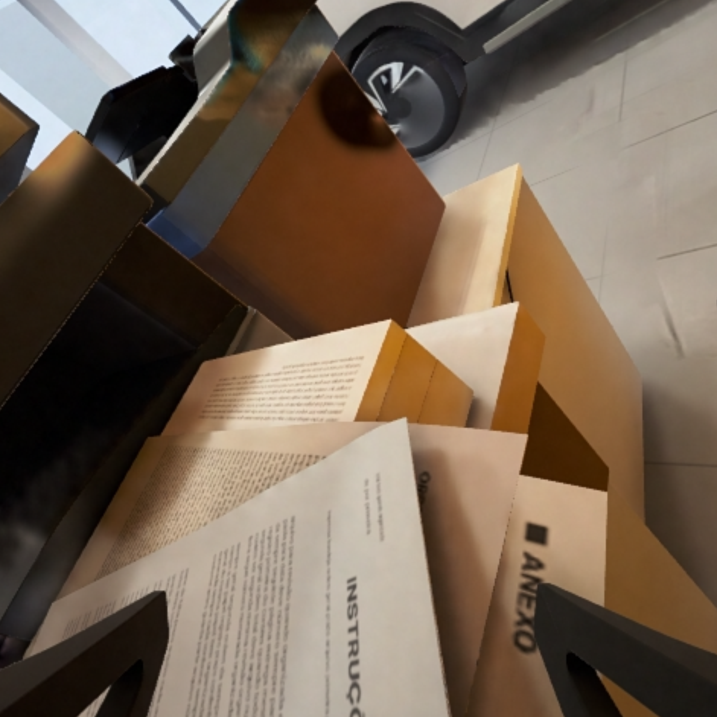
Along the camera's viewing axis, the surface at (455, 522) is 0.157 m out.
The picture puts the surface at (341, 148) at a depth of 0.666 m.
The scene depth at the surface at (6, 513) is 0.425 m.
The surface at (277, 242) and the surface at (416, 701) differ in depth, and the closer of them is the surface at (416, 701).
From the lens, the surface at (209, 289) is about 0.419 m away.
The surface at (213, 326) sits 0.418 m from the camera.
